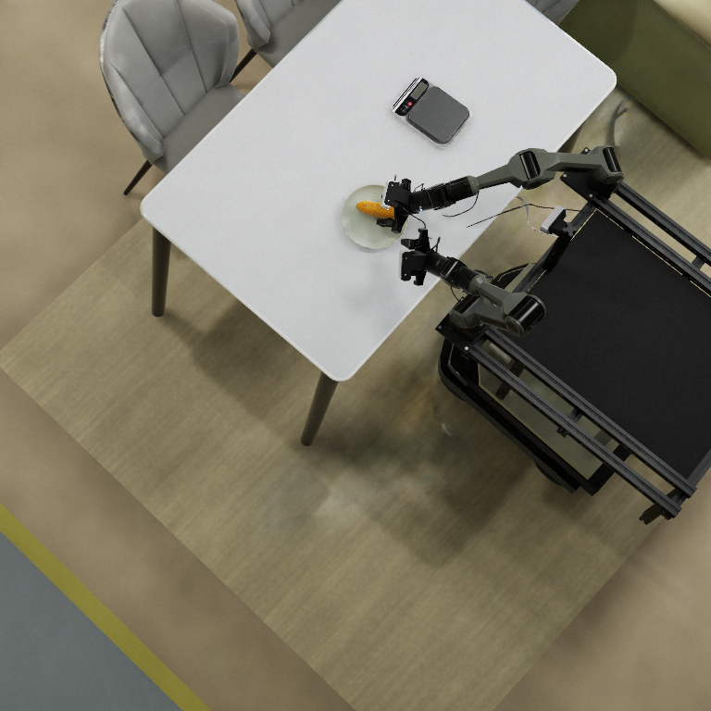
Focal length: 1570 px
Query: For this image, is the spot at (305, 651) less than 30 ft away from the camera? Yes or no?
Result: Yes
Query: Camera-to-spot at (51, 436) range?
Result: 16.2 ft
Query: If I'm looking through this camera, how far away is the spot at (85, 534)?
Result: 16.0 ft
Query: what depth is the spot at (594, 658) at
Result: 16.0 ft
